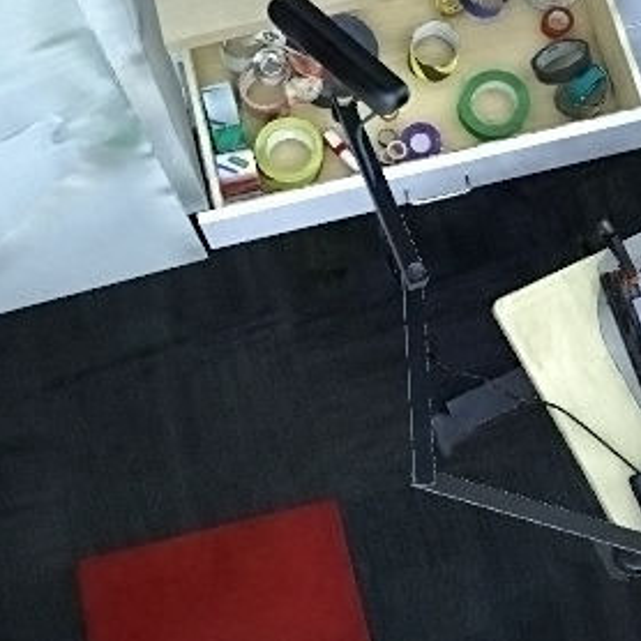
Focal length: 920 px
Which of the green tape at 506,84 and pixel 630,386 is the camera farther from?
the green tape at 506,84
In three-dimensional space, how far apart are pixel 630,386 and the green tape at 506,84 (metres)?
about 0.56 m
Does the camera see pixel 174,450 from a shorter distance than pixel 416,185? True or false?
false
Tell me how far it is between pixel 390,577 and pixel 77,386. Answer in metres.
about 0.87 m
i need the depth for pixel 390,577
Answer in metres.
about 2.10 m
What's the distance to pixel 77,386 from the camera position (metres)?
about 2.21 m
